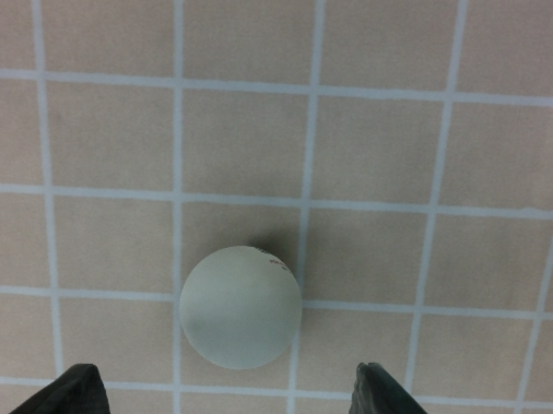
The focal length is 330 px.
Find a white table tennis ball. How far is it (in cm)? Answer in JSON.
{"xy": [240, 305], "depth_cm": 9.2}
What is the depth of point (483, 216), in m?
0.125
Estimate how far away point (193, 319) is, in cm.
9.6
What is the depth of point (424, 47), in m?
0.115
